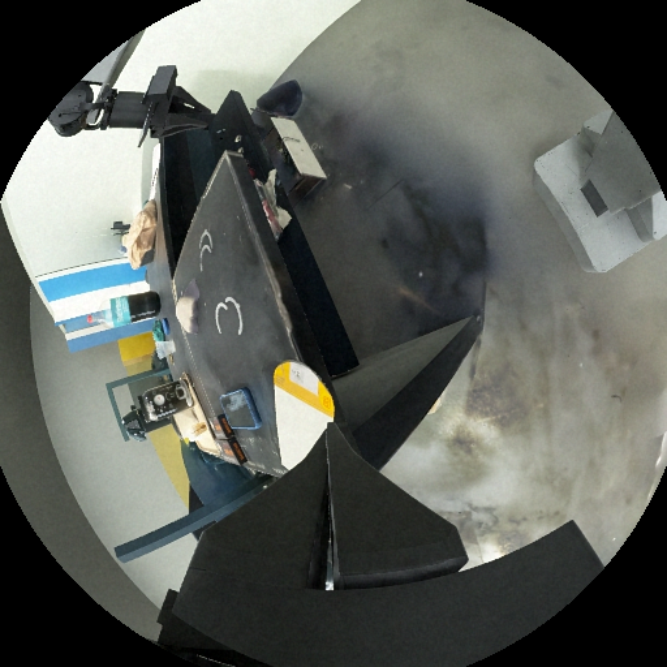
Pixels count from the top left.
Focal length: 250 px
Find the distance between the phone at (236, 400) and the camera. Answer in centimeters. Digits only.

45.0

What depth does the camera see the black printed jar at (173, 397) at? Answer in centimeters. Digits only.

64.1

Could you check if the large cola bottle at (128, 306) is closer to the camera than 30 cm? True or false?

false

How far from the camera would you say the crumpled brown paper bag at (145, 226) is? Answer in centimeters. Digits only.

66.9

